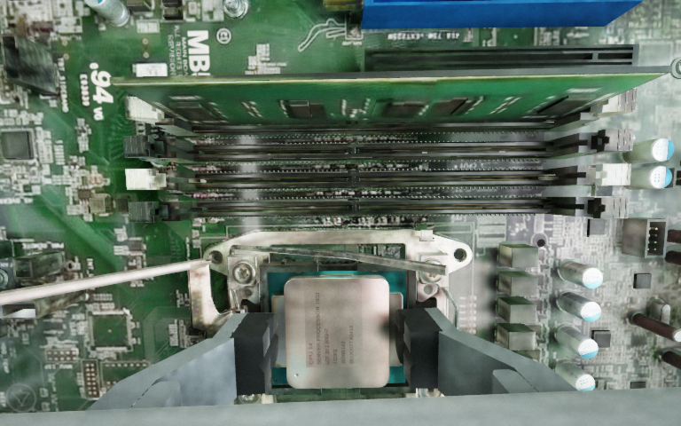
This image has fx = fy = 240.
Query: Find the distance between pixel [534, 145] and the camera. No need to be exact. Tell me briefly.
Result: 3 in.
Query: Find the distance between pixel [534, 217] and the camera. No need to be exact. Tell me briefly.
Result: 4 in.
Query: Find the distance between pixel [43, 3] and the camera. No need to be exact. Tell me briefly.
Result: 3 in.
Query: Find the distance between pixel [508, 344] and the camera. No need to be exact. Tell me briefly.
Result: 4 in.
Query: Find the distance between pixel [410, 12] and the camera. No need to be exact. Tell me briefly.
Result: 3 in.
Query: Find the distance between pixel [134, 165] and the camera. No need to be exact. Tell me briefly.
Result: 4 in.
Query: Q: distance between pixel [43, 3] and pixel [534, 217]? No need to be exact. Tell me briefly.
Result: Roughly 8 in in a straight line.
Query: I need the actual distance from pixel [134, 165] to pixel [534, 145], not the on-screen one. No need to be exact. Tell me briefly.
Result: 6 in
